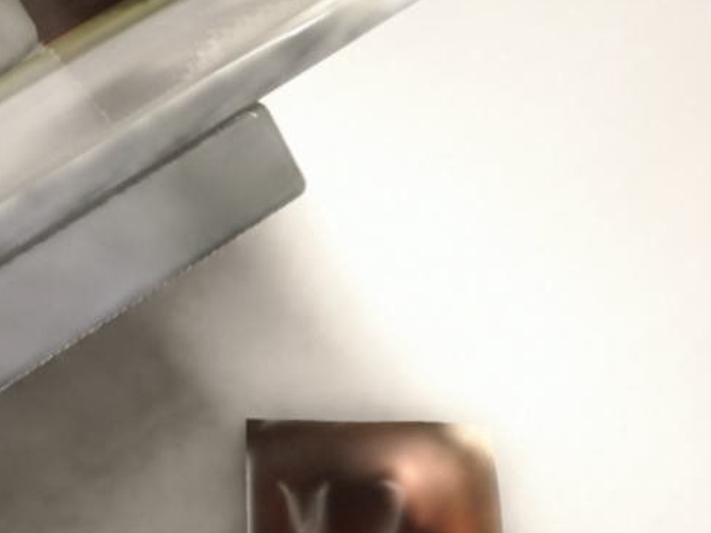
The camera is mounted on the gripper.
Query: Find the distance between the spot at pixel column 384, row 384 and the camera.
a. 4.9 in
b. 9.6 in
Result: a
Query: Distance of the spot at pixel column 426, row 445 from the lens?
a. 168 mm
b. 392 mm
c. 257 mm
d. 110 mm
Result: d
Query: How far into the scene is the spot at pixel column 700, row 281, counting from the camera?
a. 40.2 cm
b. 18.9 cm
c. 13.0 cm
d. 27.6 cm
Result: c
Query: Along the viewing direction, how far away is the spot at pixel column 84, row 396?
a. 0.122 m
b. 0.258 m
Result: a
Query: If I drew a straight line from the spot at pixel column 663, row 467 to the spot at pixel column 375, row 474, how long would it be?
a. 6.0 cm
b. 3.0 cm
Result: a
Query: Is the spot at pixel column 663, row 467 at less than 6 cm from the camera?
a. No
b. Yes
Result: a
